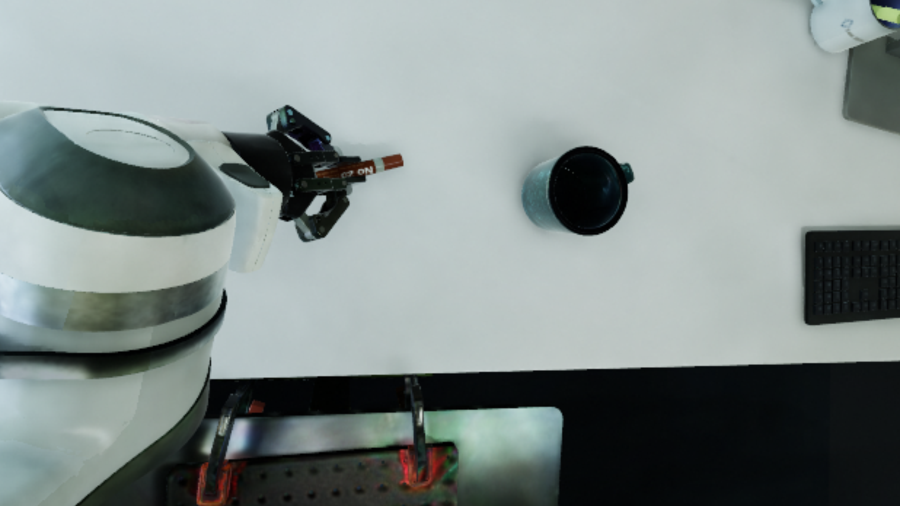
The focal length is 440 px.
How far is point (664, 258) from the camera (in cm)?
64.8
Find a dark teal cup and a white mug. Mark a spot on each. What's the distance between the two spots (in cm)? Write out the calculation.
Dark teal cup: pixel (589, 194), depth ≈ 59.5 cm
White mug: pixel (833, 24), depth ≈ 69.3 cm
Gap across the image ≈ 49.8 cm
Depth gap = 69.3 - 59.5 = 9.8 cm
Distance = √(gap across the image² + depth gap²) = √(49.8² + 9.8²) = 50.8 cm
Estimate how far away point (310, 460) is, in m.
0.49
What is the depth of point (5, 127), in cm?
19.2
